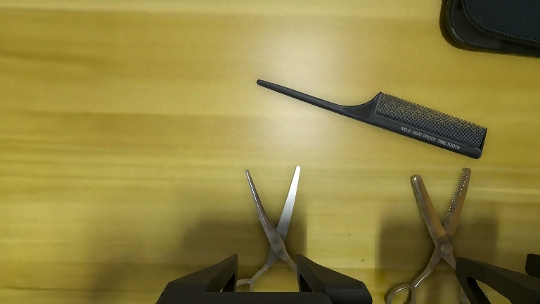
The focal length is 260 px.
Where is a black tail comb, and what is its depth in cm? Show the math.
Location: (429, 133)
Edges: (367, 123), (377, 94)
Span in pixels = sqrt((377 - 367)^2 + (123 - 94)^2) = 31 px
Real span ≈ 2.5 cm
Distance = focal length * real span / span in pixels = 260 * 2.5 / 31 = 21.0 cm
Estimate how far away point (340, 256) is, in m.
0.239
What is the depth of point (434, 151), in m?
0.222
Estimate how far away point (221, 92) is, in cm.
21.3
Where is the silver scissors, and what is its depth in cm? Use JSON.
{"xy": [275, 236], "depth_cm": 22.8}
